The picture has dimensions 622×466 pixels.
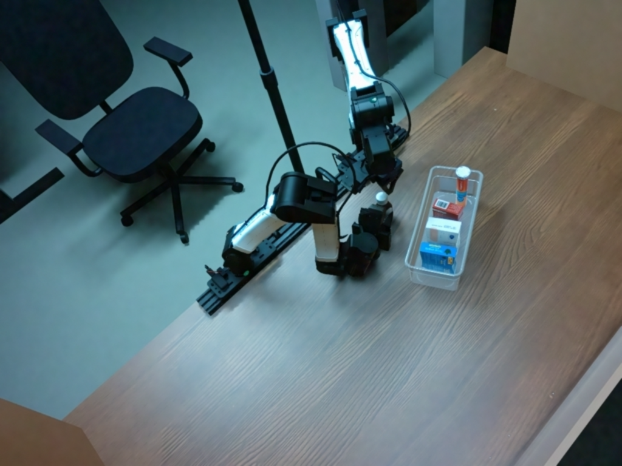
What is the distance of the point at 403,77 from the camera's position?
276.6cm

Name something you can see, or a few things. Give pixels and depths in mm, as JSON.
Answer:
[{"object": "orange tube", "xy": [460, 197], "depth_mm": 1303}]

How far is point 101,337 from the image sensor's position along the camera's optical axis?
7.327 ft

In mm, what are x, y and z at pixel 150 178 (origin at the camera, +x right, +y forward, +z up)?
(-876, 2737, 301)

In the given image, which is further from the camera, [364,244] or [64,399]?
[64,399]

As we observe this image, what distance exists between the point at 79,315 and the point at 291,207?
1727 mm

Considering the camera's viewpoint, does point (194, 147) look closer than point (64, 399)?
No

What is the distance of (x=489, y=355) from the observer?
3.663 feet

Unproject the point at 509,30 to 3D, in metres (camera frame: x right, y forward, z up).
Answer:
(1.005, 2.533, 1.026)

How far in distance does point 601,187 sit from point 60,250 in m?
2.422

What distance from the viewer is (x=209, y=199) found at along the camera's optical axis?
8.392 feet

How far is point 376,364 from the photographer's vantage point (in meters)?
1.158

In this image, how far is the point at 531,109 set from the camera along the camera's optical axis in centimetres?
148.5

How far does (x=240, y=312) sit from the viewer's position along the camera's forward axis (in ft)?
4.288

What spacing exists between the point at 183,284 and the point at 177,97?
85.7 centimetres

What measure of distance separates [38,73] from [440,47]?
1.874m

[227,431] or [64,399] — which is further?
[64,399]

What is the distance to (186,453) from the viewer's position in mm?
1134
